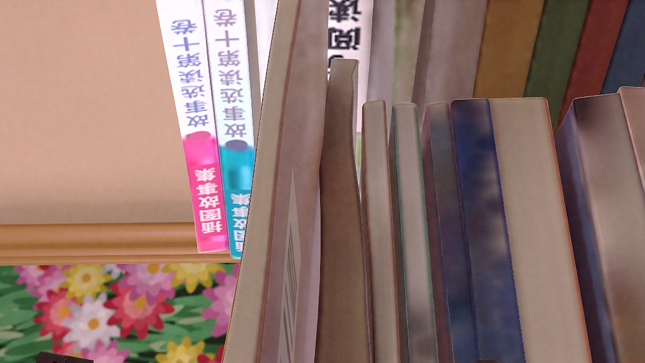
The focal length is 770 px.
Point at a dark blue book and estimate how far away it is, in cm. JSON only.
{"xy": [472, 123], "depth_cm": 20.5}
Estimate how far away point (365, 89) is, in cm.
32.7
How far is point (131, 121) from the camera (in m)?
1.07
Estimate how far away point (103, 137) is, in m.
1.06
